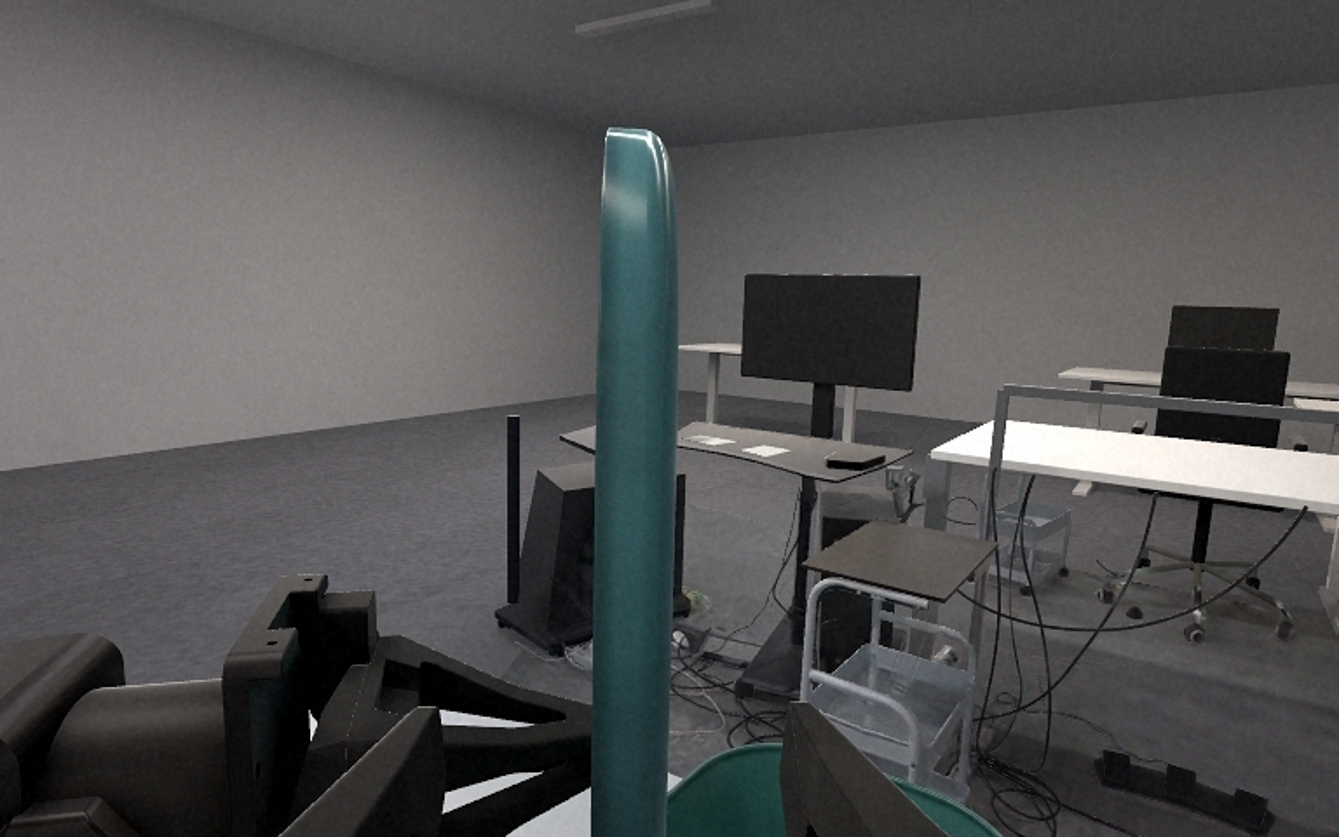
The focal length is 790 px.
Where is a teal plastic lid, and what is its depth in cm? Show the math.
Pixel: (637, 480)
Endpoints: (594, 482), (676, 483)
Apparent size = sqrt((676 - 594)^2 + (483 - 482)^2) = 82 px
True size: about 1.2 cm
Depth = focal length * true size / apparent size = 790 * 1.2 / 82 = 11.6 cm
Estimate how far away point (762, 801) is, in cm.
45.8
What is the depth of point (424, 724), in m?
0.095
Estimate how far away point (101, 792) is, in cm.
19.5
